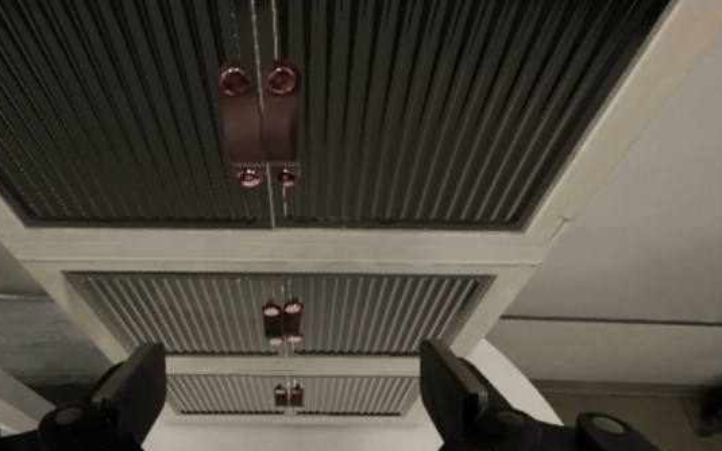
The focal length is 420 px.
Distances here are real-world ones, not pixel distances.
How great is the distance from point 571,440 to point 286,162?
0.638 feet

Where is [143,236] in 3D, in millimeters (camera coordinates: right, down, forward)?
(-179, 6, 314)

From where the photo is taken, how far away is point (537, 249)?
370 millimetres

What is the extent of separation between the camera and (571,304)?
44.49 inches

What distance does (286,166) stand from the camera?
10.35 inches

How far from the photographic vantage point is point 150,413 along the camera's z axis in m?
0.123

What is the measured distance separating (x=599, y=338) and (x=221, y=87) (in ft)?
4.533

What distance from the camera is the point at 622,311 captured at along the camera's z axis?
1.168 metres

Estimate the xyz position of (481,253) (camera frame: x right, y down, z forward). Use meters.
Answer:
(0.092, 0.017, 0.369)

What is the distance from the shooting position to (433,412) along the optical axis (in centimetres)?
13.8

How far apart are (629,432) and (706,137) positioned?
777 mm

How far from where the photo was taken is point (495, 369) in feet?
2.946

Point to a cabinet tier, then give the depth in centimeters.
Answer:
(355, 43), 20.7 centimeters

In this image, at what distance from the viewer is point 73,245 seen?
31.4 centimetres
